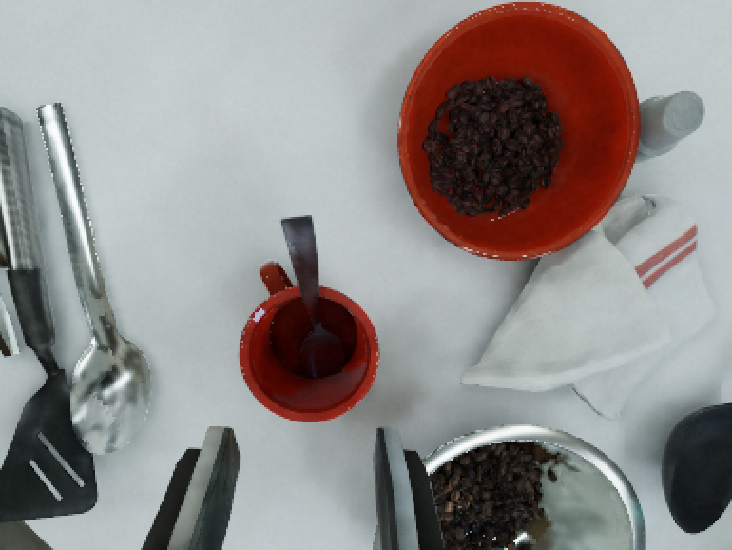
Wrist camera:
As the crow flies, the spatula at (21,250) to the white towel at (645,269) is 476 millimetres.
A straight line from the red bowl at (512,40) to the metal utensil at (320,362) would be 272 millimetres long.
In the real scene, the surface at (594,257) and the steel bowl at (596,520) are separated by 208 millimetres, point to point.
